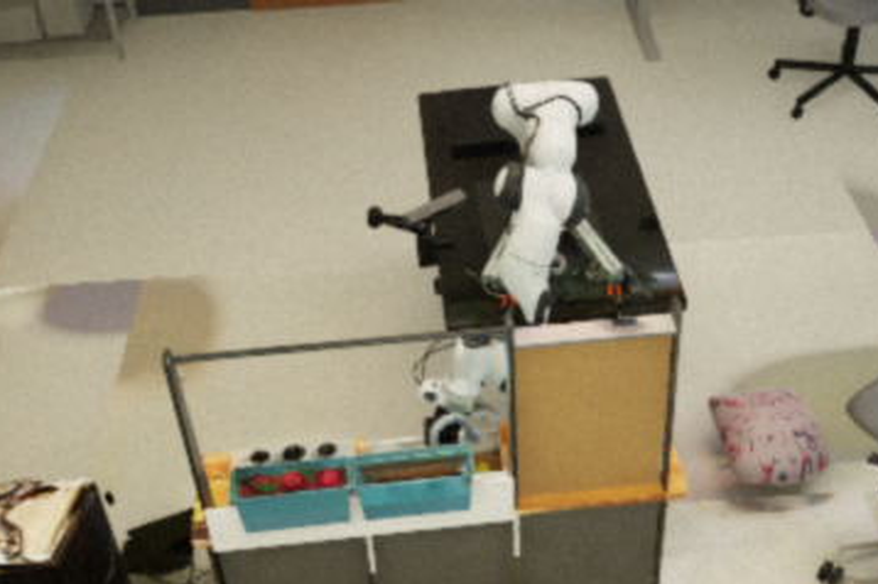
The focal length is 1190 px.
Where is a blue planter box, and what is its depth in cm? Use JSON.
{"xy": [405, 494], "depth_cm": 256.0}
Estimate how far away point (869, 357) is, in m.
3.867
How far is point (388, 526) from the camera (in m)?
2.670
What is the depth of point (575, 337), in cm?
238.1
